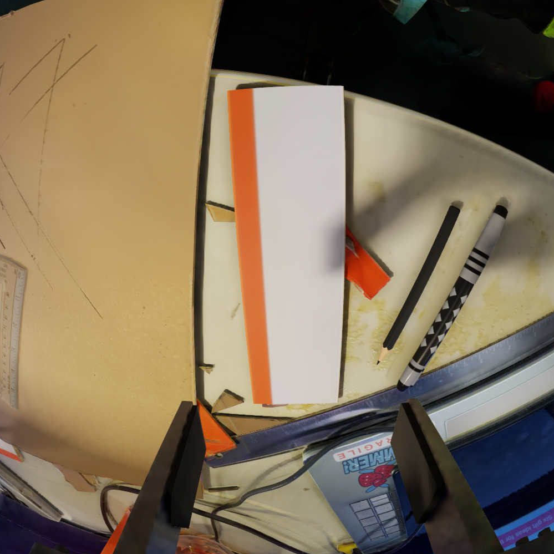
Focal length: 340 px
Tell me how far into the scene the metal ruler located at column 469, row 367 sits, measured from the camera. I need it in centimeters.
21 cm
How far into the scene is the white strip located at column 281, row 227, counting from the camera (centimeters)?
18 cm
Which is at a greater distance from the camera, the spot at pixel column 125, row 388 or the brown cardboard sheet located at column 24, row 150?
the spot at pixel column 125, row 388
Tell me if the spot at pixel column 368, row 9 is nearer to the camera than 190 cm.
yep
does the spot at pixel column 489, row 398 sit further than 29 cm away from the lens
nope
